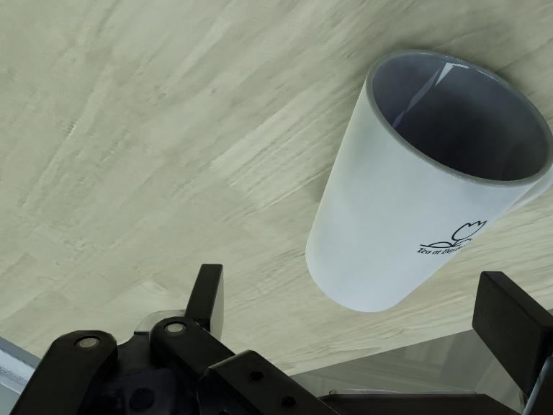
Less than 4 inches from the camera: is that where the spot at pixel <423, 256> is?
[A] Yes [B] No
B
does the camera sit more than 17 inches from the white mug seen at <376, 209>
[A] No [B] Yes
A
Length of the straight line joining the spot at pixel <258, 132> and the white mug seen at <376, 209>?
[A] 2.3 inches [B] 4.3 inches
B
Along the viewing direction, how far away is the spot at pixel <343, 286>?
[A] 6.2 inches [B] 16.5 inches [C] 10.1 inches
C
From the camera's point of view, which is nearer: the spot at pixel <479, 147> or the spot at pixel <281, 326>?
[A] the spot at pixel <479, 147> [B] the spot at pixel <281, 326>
A
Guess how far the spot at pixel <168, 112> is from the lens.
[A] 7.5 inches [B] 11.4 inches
B
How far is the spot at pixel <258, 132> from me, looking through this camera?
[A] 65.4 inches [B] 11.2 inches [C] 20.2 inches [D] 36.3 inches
B
